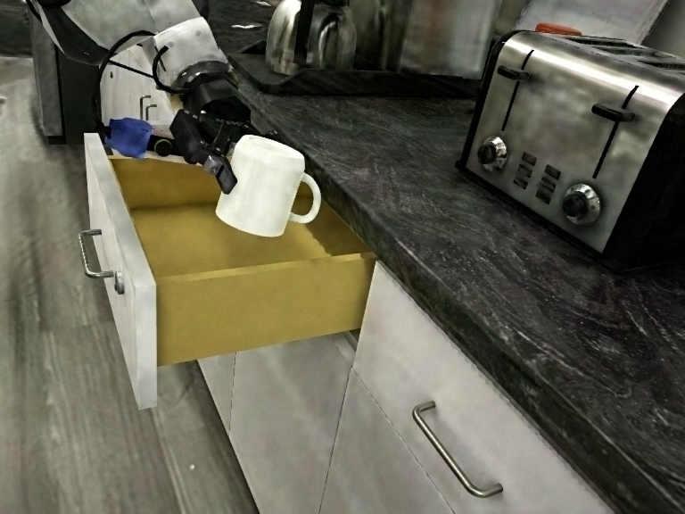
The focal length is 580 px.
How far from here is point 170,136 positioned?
71.9 cm

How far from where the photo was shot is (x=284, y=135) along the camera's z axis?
80.8 centimetres

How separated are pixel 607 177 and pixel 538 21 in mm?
619

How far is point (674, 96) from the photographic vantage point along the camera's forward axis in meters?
0.519

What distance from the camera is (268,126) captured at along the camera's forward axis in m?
0.856

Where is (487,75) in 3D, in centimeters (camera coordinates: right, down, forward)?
(17.7, -22.1, 70.3)

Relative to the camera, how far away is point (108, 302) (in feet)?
5.926

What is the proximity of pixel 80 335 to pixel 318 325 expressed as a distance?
3.969 feet

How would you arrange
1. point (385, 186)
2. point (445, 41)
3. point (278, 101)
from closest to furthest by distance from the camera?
point (385, 186), point (278, 101), point (445, 41)

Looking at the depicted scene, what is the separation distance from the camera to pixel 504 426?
1.589ft

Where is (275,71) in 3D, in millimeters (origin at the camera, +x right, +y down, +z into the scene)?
(-119, -326, 1015)

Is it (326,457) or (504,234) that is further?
(326,457)

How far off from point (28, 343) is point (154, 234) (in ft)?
3.396

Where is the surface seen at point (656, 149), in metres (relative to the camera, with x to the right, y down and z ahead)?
(0.289, -0.099, 0.531)

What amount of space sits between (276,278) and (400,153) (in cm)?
28.2

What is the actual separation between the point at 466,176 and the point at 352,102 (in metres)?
0.312

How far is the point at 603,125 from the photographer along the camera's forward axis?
57.5 centimetres

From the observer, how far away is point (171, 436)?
140.4cm

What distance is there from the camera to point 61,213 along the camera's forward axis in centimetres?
222.7

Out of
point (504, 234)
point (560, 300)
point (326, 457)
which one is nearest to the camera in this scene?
point (560, 300)

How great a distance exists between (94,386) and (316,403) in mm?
914

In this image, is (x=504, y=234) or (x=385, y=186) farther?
(x=385, y=186)

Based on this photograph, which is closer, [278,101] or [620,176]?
[620,176]
